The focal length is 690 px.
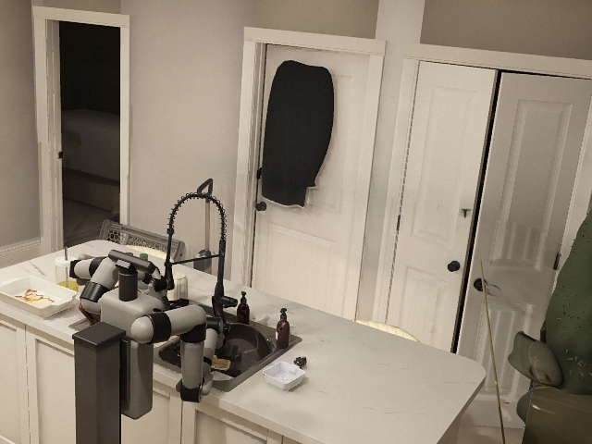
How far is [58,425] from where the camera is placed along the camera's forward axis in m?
3.05

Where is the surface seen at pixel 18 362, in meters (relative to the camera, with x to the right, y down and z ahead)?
(-1.246, 0.630, 3.081)

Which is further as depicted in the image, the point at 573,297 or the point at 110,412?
the point at 573,297

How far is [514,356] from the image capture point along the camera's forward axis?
11.096ft

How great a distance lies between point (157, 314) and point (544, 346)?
80.33 inches

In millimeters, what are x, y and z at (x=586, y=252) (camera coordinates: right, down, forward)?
(1362, 141, 3207)

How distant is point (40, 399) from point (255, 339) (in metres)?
1.03

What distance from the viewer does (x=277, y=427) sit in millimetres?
2325

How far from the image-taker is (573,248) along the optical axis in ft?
10.84

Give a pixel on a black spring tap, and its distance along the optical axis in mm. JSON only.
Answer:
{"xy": [232, 319], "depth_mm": 3028}

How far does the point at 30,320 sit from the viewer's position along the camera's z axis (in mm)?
2923

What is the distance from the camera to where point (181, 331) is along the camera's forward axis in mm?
2179

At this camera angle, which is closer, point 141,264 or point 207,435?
point 141,264

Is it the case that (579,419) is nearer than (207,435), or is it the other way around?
(207,435)

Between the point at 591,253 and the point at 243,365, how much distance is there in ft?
5.54

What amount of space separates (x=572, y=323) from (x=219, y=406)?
5.905 feet

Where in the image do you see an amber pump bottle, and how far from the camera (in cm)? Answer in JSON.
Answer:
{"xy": [280, 343], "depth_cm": 281.3}

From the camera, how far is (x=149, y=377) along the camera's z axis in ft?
7.47

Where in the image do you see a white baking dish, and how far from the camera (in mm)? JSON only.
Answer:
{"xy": [39, 297], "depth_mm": 3093}

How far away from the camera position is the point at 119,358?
219.3 cm
